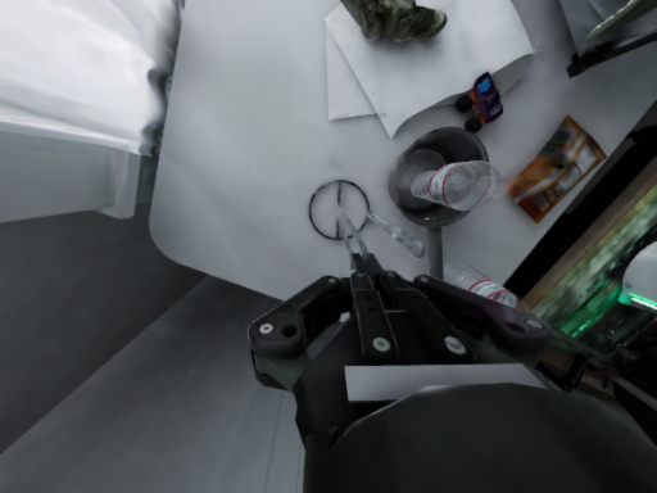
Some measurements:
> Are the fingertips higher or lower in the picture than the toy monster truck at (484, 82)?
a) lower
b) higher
a) lower
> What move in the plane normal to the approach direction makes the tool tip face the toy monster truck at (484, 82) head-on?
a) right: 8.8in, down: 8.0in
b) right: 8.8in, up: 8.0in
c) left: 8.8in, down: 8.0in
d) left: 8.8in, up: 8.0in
b) right: 8.8in, up: 8.0in
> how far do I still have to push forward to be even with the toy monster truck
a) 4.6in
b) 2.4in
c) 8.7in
c) 8.7in
